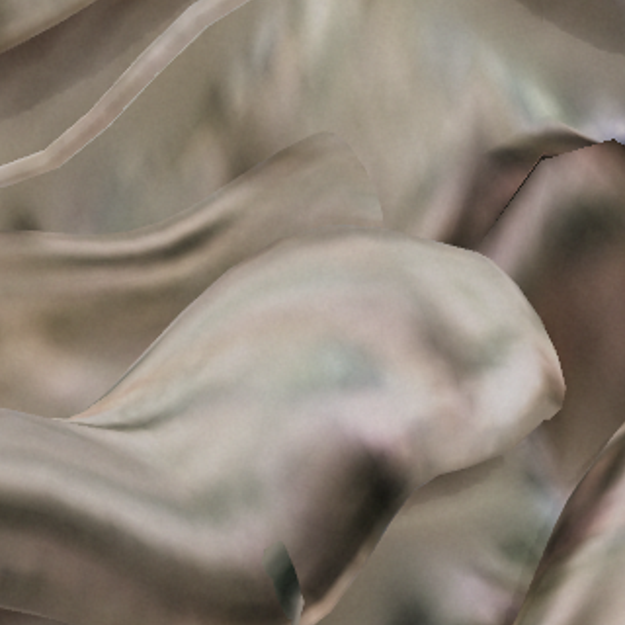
<question>So which is further, the surface at <155, 411> or the surface at <243, 125>?</question>
<answer>The surface at <243, 125></answer>
<question>What distance is the surface at <588, 34> from the camera at?</question>
<answer>Approximately 10.5 cm</answer>
<question>the camera and the surface at <342, 286> less than 18 cm apart?</question>
<answer>Yes</answer>
<question>From where this photo was taken, how far away is the surface at <307, 147>?</question>
<answer>Approximately 9.9 cm</answer>
